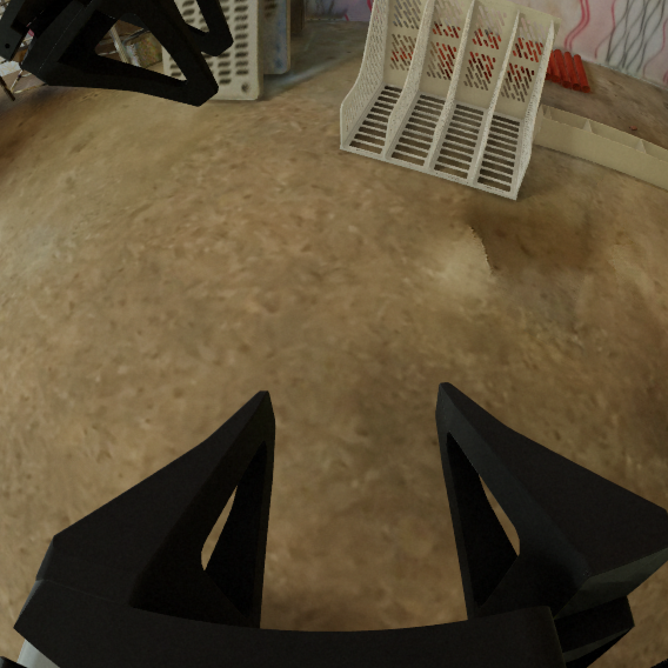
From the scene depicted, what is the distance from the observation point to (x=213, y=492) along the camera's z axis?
67 millimetres

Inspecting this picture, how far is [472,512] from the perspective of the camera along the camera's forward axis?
92 millimetres

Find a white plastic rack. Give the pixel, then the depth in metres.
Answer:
(520,158), 0.653 metres

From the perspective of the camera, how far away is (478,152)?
2.181 feet

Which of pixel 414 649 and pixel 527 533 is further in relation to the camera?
pixel 527 533

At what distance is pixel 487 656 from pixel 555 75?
1159mm

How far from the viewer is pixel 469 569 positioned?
8.3 cm

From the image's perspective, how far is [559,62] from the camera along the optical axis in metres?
0.799

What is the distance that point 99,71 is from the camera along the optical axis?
120mm

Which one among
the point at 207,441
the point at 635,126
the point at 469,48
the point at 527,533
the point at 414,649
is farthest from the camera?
the point at 635,126

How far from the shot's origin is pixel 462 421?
0.289 ft

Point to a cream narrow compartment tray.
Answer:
[649,157]

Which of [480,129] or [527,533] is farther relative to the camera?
[480,129]

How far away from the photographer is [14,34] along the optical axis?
83 millimetres

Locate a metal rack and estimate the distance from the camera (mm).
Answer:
(9, 92), 910 mm

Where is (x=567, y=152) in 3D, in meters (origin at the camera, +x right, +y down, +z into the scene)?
(0.491, -0.375, 0.672)

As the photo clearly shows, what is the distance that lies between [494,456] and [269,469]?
2.50 inches

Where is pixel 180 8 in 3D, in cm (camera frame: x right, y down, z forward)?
(-34.5, -69.6, 61.3)

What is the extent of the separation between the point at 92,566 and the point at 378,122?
32.09 inches

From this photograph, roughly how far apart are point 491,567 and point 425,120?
2.658 feet
